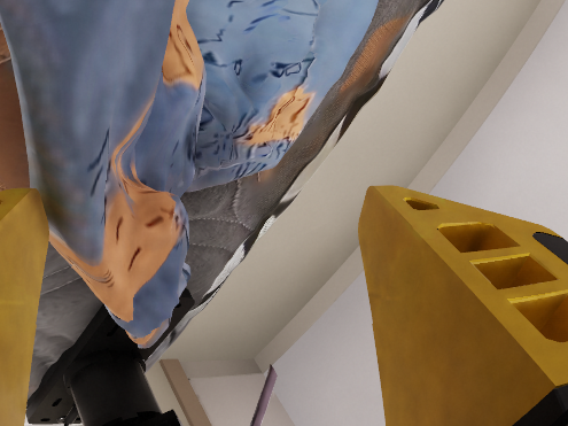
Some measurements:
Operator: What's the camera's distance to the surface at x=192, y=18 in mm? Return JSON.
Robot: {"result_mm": 230}
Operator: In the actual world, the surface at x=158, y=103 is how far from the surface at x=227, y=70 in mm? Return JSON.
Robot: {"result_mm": 89}
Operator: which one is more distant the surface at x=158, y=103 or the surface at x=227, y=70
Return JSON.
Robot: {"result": "surface at x=227, y=70"}
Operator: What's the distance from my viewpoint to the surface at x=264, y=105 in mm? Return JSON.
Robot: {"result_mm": 276}
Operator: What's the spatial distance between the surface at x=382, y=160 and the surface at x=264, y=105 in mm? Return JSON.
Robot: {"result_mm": 1207}
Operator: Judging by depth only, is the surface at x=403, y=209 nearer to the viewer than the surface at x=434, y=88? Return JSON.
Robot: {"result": true}
